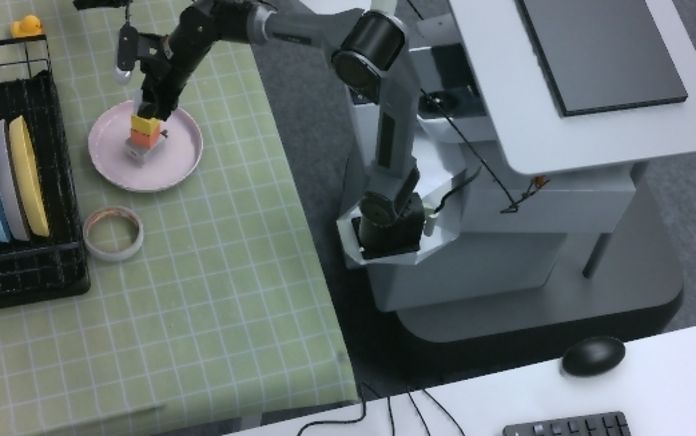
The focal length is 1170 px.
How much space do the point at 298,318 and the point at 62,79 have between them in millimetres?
595

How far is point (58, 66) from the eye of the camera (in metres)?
2.003

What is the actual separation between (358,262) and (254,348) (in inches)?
8.42

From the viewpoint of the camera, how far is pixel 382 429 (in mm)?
1700

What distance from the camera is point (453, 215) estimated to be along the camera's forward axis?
6.832 ft

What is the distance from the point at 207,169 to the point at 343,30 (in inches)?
19.41

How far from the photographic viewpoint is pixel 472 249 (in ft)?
7.426

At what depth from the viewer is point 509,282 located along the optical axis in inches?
95.59

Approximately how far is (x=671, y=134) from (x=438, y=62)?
1.399 ft

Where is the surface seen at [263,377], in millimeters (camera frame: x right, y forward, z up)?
(-125, 1735, -237)

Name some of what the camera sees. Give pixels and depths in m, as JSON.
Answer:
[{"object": "pink plate", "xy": [114, 134], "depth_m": 1.935}, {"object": "mouse", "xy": [609, 352], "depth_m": 1.775}, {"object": "light gray block", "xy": [159, 143], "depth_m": 1.905}]

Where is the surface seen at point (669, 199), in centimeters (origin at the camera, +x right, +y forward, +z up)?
(80.3, 290.6, 4.5)

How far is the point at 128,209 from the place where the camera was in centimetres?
184.5

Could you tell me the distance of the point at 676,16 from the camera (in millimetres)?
2126

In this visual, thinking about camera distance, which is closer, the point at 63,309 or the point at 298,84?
the point at 63,309

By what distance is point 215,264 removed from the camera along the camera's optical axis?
1830mm

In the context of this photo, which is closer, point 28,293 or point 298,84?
point 28,293

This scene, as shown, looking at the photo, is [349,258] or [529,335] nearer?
[349,258]
